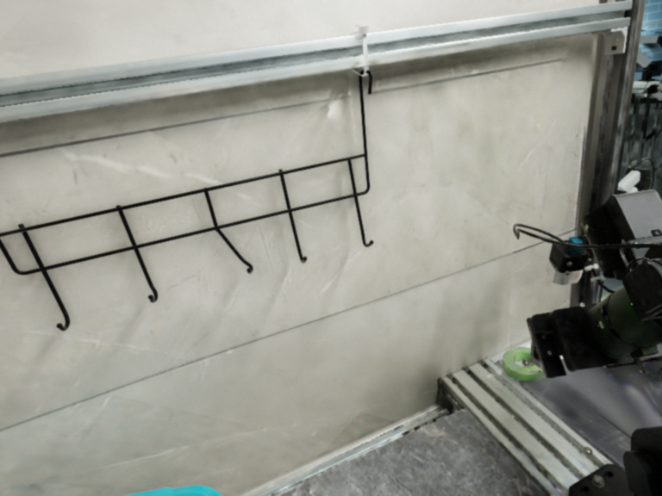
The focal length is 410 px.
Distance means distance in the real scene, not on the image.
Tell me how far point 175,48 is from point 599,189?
578 millimetres

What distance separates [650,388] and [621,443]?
0.116 m

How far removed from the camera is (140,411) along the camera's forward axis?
0.474 m

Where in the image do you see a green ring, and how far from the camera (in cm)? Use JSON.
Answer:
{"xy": [513, 352], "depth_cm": 62.1}

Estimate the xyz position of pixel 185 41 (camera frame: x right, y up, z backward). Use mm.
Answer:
(-128, 183, -369)

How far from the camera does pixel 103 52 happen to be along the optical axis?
0.353 meters

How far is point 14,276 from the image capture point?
1.268 ft

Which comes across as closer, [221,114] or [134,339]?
[221,114]

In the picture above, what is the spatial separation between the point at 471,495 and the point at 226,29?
1.797 ft

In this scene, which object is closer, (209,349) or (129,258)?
(129,258)

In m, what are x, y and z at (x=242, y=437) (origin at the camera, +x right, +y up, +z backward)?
(-0.113, -0.244, -0.533)

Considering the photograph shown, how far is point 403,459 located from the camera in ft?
1.668

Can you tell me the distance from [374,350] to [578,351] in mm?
251

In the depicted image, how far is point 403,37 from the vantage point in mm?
390

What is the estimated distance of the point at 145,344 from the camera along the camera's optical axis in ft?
1.476

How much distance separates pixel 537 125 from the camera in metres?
0.531

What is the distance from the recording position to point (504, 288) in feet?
2.003

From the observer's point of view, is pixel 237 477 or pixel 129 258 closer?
pixel 129 258
